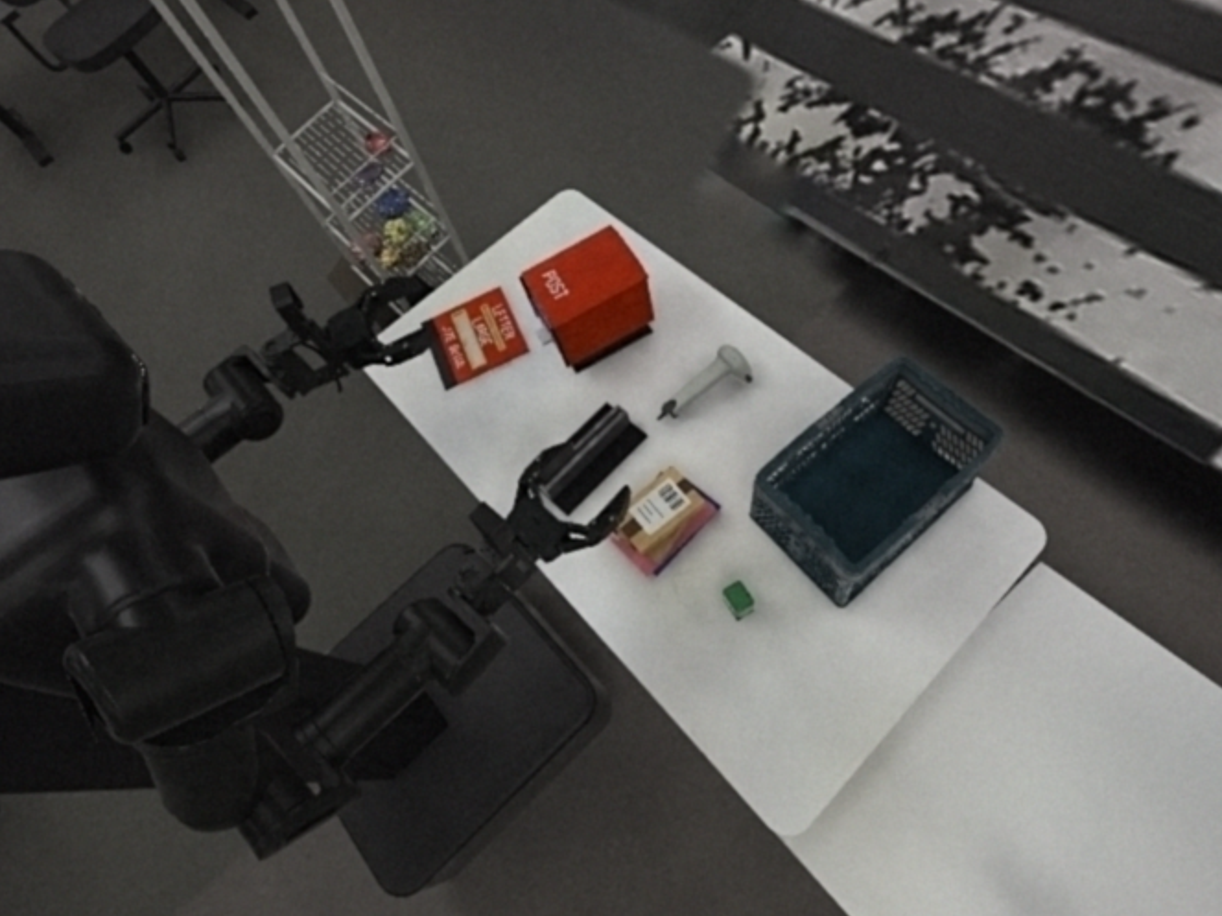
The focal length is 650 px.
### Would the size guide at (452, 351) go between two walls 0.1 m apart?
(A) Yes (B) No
B

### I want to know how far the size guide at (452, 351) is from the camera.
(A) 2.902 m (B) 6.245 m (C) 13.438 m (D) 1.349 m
D

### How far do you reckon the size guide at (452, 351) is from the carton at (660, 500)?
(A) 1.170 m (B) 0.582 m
B

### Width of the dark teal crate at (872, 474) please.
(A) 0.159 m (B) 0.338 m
B

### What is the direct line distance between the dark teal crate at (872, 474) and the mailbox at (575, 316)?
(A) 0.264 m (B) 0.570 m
B

